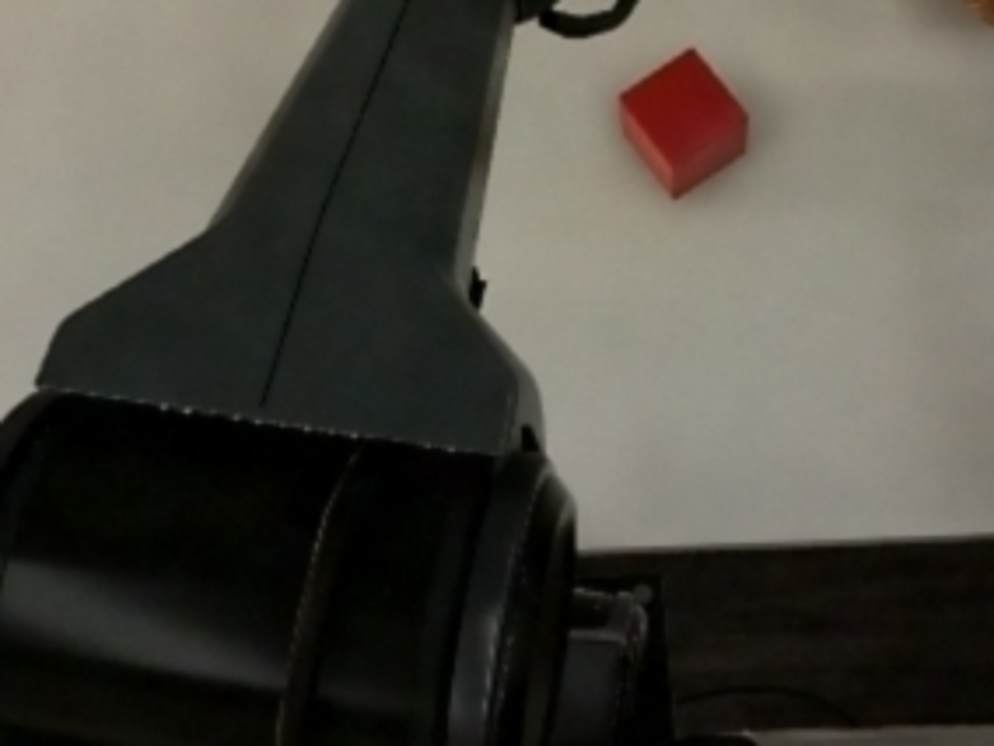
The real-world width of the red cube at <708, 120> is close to 5.8 cm.
